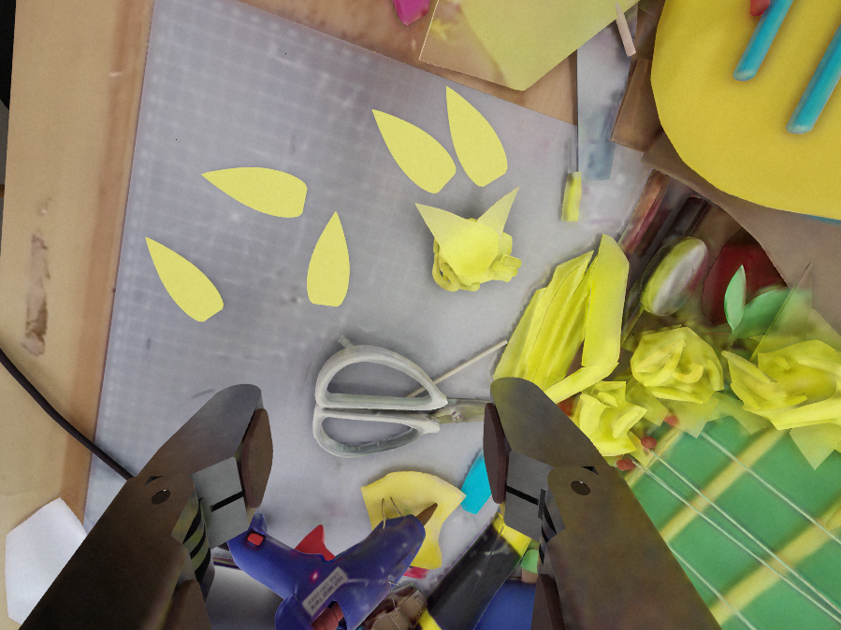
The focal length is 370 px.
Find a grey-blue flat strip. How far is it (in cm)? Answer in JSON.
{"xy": [593, 93], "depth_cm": 21.3}
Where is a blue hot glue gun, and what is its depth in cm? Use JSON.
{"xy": [308, 578], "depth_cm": 22.7}
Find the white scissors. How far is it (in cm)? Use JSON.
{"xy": [372, 406], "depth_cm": 24.1}
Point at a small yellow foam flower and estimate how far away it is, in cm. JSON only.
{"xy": [481, 239], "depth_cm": 20.6}
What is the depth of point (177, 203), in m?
0.217
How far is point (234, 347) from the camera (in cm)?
24.3
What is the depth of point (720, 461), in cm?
21.1
